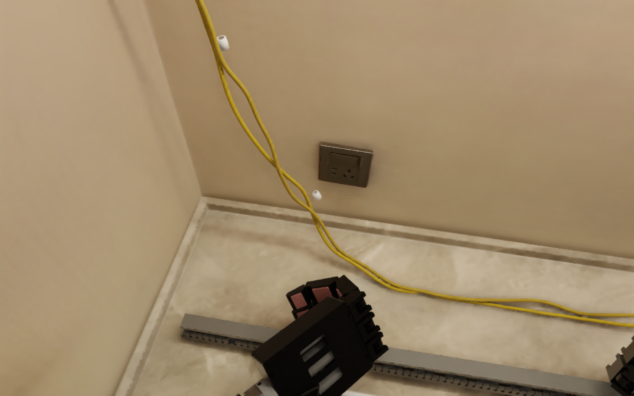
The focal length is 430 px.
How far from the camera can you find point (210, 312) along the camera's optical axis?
0.750 m

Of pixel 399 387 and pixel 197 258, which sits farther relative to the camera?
pixel 197 258

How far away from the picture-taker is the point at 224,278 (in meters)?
0.792

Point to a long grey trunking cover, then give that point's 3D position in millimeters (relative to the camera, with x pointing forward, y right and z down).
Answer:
(469, 367), at (647, 231, 256)

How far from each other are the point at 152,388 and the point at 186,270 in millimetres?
210

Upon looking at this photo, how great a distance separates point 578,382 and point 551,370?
6.8cm

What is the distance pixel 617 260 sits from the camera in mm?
814

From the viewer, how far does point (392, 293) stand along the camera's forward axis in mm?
781

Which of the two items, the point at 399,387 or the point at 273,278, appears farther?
the point at 273,278

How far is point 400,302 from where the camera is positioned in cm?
77.1

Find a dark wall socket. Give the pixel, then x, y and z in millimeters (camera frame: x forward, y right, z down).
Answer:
(337,167), at (747, 36, -52)

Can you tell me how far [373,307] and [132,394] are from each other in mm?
414

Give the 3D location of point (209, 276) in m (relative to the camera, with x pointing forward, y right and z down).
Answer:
(0.795, -0.200, 0.146)

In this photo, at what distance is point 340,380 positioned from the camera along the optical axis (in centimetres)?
55.1

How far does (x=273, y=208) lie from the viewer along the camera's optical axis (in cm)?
87.4

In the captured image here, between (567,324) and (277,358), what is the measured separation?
54.7 cm

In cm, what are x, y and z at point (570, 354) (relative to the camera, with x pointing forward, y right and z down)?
(71.8, 42.6, 26.3)

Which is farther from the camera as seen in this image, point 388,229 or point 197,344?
point 388,229

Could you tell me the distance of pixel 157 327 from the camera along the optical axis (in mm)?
721
